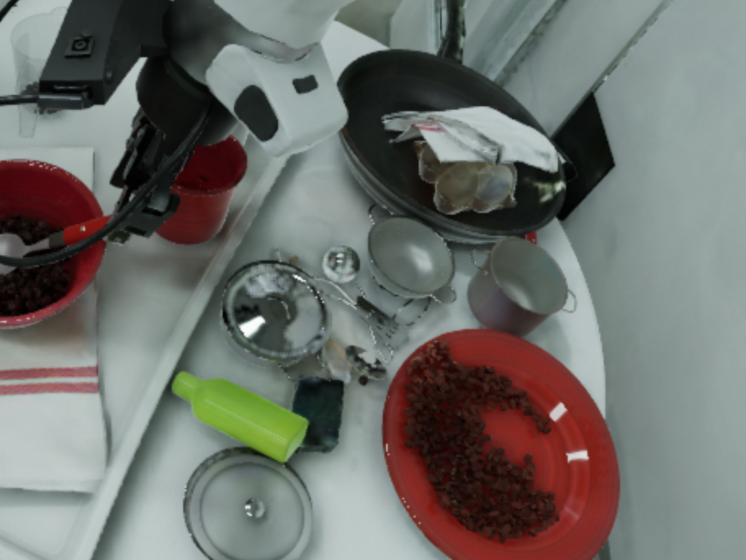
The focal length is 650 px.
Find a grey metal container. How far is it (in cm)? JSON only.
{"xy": [519, 266], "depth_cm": 72.8}
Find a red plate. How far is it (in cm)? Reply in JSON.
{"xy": [575, 423], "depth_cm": 67.3}
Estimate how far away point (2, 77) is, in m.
0.54
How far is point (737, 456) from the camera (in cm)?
67.4
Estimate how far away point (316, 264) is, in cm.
63.2
